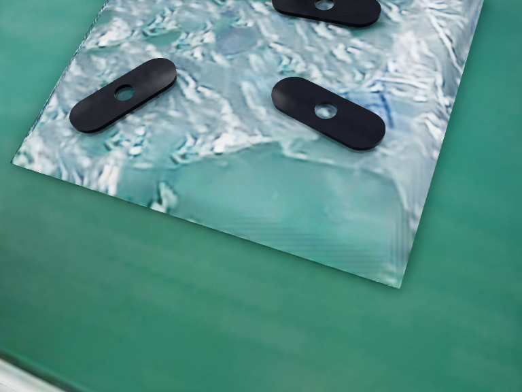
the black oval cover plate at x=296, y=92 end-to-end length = 4 centimeters
